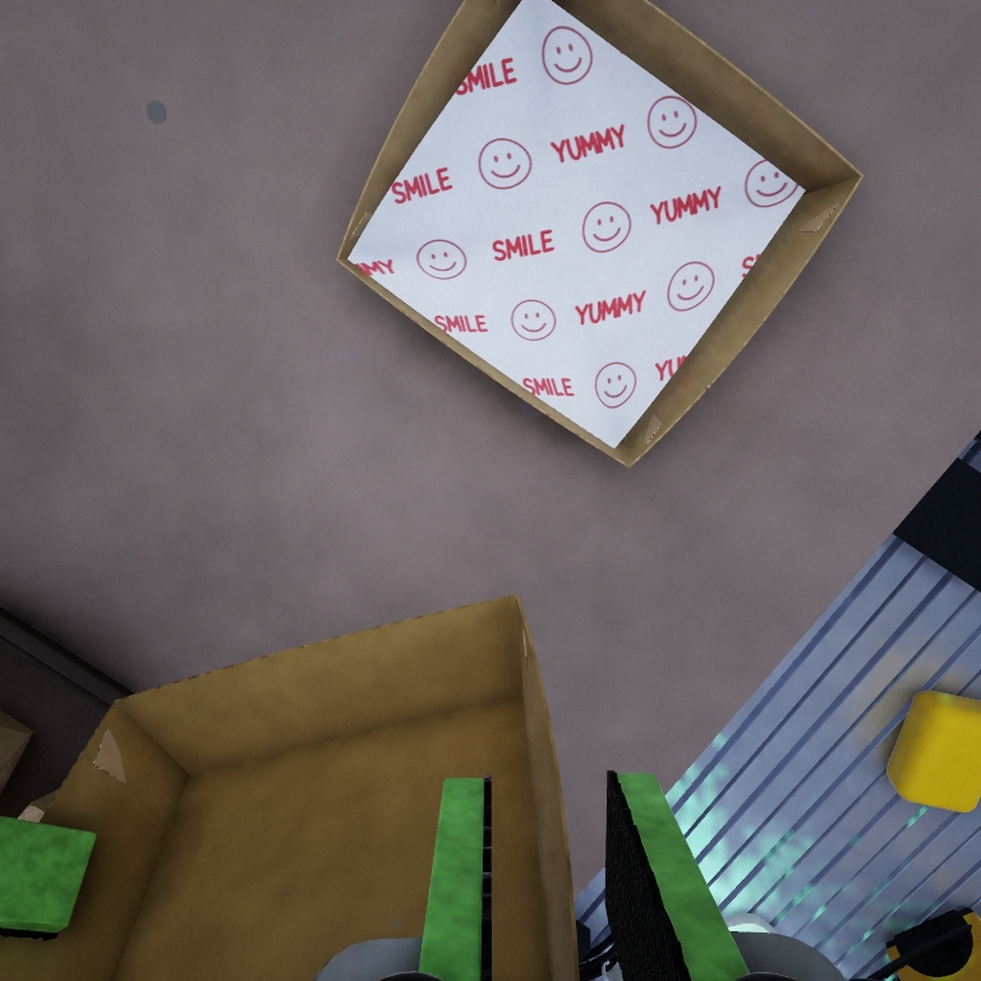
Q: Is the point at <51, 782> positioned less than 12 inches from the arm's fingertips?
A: No
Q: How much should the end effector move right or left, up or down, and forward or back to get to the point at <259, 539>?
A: Move 5.0 inches left, 0.4 inches up and 8.8 inches forward.
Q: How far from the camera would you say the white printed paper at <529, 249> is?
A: It's 10.3 inches away.
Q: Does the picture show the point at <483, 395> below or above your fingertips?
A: In the picture, the point at <483, 395> is above the fingertips.
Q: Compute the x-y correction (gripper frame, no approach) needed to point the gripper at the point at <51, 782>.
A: To center the point at <51, 782> on the tool axis, the gripper moves 10.9 inches left and 5.8 inches down.
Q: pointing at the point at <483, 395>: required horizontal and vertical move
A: You'd go 0.5 inches left and 3.2 inches up.
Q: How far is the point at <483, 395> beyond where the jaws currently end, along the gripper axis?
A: Around 7.6 inches to go.
